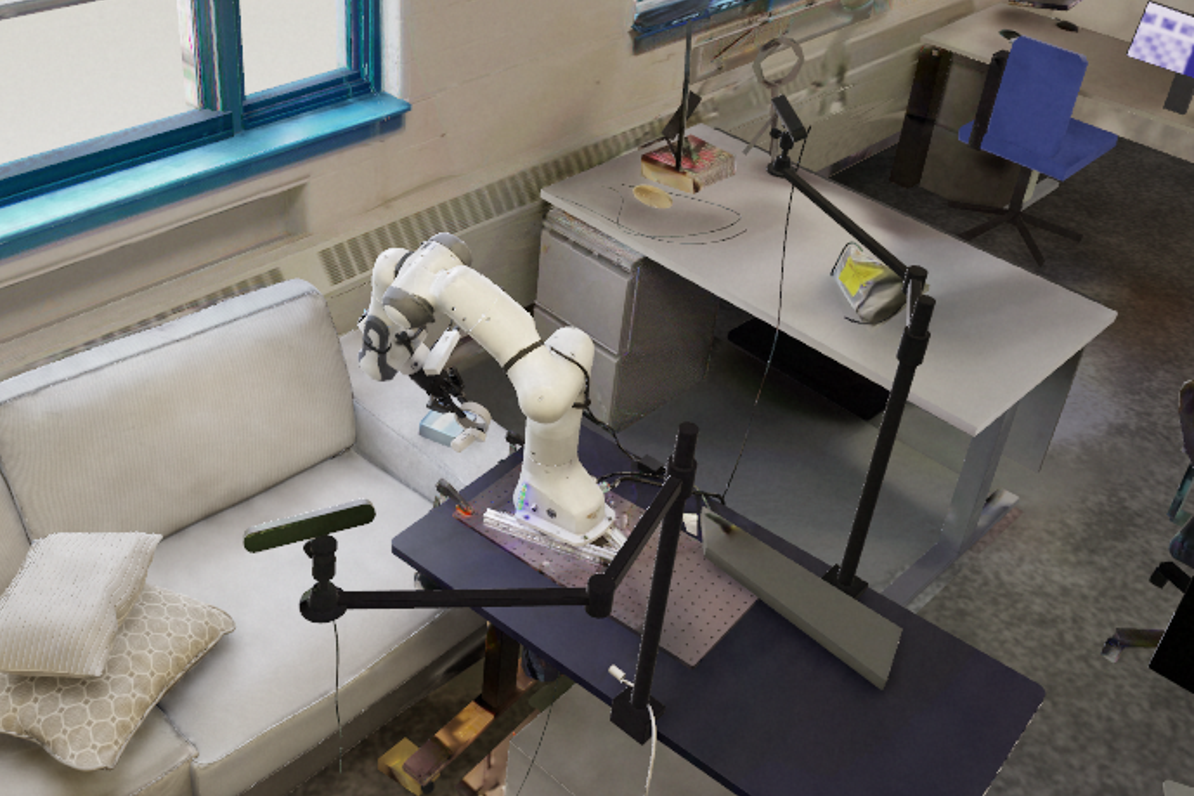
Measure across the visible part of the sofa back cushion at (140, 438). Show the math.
Physical size: about 90.0 cm
Endpoints: (10, 485), (346, 365)
Apparent size = sqrt((346 - 10)^2 + (485 - 365)^2) = 357 px
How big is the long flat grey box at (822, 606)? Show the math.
Physical size: about 48.2 cm
Endpoints: (700, 515), (892, 659)
Apparent size = sqrt((892 - 700)^2 + (659 - 515)^2) = 240 px
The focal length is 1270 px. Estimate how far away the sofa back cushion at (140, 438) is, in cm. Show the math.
Depth = focal length * physical size / apparent size = 1270 * 90.0 / 357 = 320.2 cm
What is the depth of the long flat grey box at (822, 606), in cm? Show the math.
Depth = focal length * physical size / apparent size = 1270 * 48.2 / 240 = 255.1 cm
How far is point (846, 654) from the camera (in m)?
2.447
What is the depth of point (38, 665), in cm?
242.9
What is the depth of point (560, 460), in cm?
259.5
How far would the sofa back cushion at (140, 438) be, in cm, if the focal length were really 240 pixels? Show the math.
Depth = focal length * physical size / apparent size = 240 * 90.0 / 357 = 60.5 cm
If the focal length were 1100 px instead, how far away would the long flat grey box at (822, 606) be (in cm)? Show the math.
Depth = focal length * physical size / apparent size = 1100 * 48.2 / 240 = 220.9 cm
